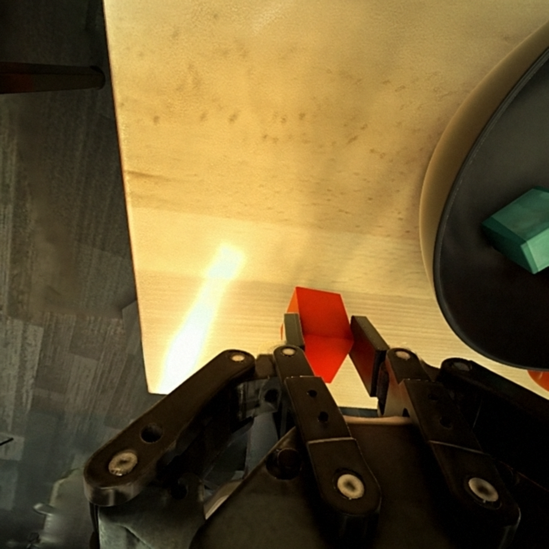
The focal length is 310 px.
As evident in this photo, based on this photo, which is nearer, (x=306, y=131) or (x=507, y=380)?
(x=507, y=380)

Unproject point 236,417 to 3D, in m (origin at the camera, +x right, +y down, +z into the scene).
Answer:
(-0.013, 0.048, 0.105)

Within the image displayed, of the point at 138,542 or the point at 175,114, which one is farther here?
the point at 175,114

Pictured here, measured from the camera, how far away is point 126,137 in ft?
0.519

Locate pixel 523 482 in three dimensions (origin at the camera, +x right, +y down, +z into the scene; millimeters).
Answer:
(55, 46, 69)

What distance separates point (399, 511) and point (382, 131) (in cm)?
15.7

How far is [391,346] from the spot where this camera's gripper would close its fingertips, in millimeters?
38

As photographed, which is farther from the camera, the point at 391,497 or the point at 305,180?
the point at 305,180

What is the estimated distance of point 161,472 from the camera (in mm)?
72

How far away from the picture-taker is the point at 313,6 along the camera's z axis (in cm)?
13.2

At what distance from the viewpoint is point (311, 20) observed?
0.135 metres

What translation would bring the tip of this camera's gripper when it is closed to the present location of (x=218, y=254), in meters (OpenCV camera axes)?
(-0.060, -0.043, 0.033)

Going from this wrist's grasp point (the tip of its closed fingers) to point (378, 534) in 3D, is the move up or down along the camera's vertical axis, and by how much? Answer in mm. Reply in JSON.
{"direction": "down", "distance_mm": 17}

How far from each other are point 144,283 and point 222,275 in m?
0.052

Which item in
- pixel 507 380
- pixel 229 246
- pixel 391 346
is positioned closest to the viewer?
pixel 507 380

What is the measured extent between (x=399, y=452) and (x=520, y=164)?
0.550 feet

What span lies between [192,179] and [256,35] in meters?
0.073

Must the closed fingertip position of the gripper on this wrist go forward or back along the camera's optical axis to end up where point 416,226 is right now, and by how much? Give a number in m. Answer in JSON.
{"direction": "forward", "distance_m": 0.026}

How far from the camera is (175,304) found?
0.702 feet

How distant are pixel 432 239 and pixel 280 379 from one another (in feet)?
0.263

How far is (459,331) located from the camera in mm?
144

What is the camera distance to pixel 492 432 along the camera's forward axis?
0.320ft

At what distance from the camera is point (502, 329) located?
173mm

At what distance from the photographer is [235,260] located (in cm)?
19.7

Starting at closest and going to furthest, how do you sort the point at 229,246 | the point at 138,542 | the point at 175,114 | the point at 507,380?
the point at 138,542 < the point at 507,380 < the point at 175,114 < the point at 229,246

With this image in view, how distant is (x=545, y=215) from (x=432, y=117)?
7.5 centimetres

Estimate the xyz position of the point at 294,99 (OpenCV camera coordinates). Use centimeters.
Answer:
(1.0, -8.5, 15.1)
